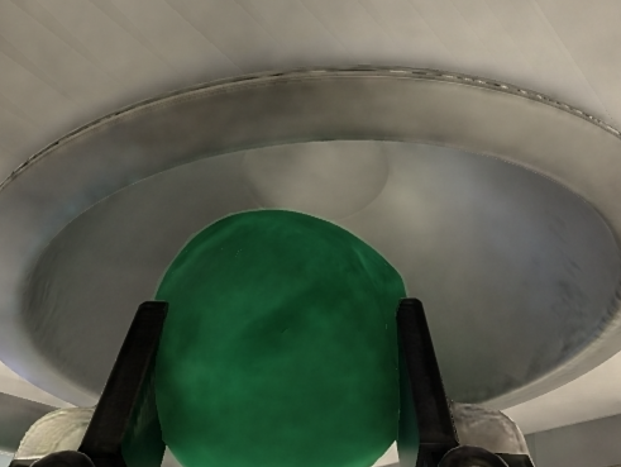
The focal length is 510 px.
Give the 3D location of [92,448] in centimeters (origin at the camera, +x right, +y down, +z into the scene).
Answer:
(-3.6, 3.5, 8.2)

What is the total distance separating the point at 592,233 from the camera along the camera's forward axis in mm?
118

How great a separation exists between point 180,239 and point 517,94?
0.127 metres

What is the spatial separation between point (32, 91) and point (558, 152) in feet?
0.251

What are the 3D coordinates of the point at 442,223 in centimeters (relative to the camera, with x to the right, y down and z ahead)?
(4.6, -0.3, 17.5)

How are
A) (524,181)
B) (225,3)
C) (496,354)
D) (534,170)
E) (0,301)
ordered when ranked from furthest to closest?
(496,354) → (524,181) → (0,301) → (534,170) → (225,3)

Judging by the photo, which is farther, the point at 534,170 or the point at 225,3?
the point at 534,170

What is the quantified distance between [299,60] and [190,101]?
0.61 inches

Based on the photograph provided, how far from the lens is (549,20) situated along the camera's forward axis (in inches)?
2.53

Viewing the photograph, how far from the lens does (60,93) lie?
0.070 m

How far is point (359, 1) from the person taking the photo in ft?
0.202

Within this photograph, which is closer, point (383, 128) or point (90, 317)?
point (383, 128)

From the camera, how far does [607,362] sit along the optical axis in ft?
0.493

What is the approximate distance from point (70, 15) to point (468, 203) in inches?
5.11

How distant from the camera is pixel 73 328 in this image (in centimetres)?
14.0

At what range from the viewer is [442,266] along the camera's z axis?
182mm

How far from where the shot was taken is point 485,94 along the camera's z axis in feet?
0.229

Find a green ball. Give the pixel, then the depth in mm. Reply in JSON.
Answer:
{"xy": [313, 318], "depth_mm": 91}
